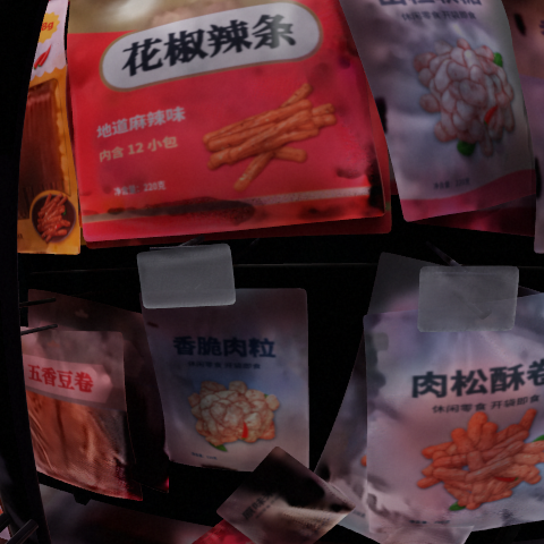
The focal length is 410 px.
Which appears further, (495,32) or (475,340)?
(475,340)

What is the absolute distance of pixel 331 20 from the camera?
11.23 inches

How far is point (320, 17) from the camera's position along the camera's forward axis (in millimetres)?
283

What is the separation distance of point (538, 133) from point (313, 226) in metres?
0.23

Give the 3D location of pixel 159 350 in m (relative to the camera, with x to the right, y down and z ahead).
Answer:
(-0.120, 0.085, 0.422)

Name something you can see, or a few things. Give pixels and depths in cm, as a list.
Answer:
- snack packet [275, 524]: 40.1 cm

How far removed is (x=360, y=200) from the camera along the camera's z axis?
0.31 m

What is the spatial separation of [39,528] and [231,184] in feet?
0.86

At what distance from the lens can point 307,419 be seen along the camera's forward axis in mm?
412

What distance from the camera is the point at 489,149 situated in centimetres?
29.9

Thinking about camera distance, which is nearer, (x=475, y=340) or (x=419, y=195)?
(x=419, y=195)

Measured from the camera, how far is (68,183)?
351mm

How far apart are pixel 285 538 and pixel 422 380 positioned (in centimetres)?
23.3

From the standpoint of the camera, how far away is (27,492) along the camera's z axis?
150 mm

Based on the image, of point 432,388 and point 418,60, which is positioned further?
point 432,388

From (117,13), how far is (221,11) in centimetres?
9.5

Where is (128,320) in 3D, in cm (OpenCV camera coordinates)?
(-15.8, 5.3, 43.1)

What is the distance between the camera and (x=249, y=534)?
41.6 cm
